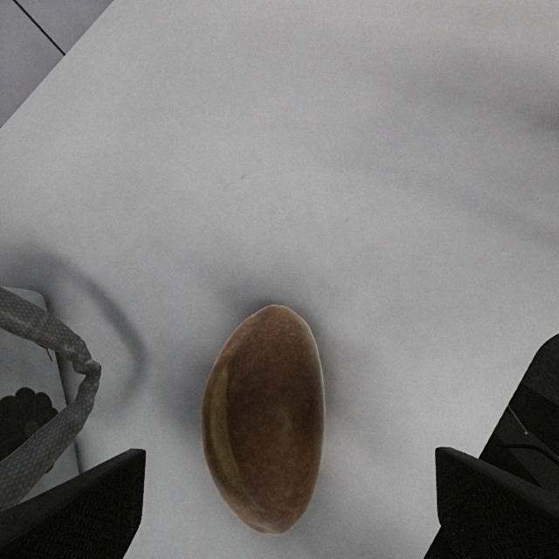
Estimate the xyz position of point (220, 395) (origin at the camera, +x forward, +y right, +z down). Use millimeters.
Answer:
(130, -28, 55)

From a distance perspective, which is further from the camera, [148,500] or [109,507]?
[148,500]

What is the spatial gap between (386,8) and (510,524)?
36.4 cm

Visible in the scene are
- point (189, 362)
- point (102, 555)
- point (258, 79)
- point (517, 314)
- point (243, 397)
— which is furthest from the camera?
point (258, 79)

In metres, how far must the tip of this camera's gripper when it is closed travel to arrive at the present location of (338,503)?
0.099

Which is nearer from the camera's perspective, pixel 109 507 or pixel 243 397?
pixel 109 507

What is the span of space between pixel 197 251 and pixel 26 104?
1.110 ft

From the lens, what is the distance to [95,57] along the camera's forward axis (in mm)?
338

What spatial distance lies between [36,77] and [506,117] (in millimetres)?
518

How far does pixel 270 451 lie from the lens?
117mm

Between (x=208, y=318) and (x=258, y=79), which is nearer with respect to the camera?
(x=208, y=318)

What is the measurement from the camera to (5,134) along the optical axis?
0.335 meters

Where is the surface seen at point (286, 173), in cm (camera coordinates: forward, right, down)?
(22.8, 0.5, -8.8)

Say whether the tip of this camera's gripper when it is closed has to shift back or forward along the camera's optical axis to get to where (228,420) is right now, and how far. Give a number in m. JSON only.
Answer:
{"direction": "forward", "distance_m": 0.032}

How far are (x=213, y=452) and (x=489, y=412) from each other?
0.150 metres

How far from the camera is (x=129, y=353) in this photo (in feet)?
0.704

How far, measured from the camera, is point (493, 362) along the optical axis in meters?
0.160

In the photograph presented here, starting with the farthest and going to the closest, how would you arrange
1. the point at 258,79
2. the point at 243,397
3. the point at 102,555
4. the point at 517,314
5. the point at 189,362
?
the point at 258,79, the point at 189,362, the point at 517,314, the point at 243,397, the point at 102,555

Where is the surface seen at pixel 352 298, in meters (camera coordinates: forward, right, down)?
(0.188, 0.050, 0.013)

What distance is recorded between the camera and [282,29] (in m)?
0.277

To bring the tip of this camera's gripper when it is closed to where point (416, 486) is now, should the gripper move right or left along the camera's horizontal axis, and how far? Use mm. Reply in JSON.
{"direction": "right", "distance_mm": 72}

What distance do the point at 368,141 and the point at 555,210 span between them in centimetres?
13.2

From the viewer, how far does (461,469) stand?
0.075 metres

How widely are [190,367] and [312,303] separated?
10.0 centimetres

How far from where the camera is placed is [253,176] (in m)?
0.235

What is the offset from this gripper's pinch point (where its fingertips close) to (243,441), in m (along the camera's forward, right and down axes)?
(0.030, -0.019, 0.006)

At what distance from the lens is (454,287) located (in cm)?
17.5
